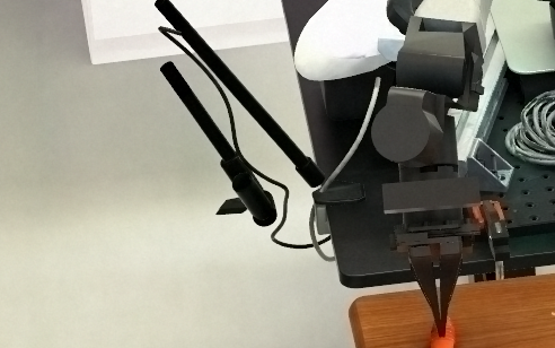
Estimate, in the real 3D scene, the distance from the surface at <390, 306> to the surface at <417, 83>. Measure in metres. Just the number. 0.25
What is the distance between the camera and the surface at <390, 306>, in metres? Just the number. 4.20
How much distance separates the camera from the surface at <525, 156>, in metres? Just the number. 4.45
How far into the scene is the surface at <528, 83>, counting from the camera, in metres? Just the number. 4.55
Quick check: how far is the surface at <528, 83> from the surface at <358, 200>, in metres? Just the number. 0.25
Estimate the distance that separates the surface at <525, 156> and the surface at <432, 309>. Measure in metres. Just the number. 0.41
Is the surface at <358, 200> in excess of 6.3 metres from the lens? no
Depth estimate for the surface at <266, 223>, please. Measure in metres. Just the number. 4.38
